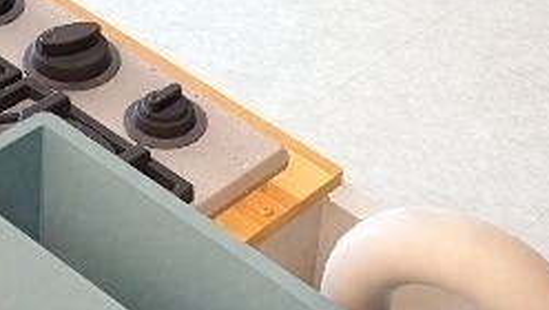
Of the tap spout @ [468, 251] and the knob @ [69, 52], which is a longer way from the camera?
knob
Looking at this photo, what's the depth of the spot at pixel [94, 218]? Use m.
0.567
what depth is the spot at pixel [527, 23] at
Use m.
1.870
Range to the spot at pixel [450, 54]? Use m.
1.807
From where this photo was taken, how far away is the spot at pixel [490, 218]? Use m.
1.580
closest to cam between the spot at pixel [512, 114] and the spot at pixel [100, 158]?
spot at pixel [100, 158]
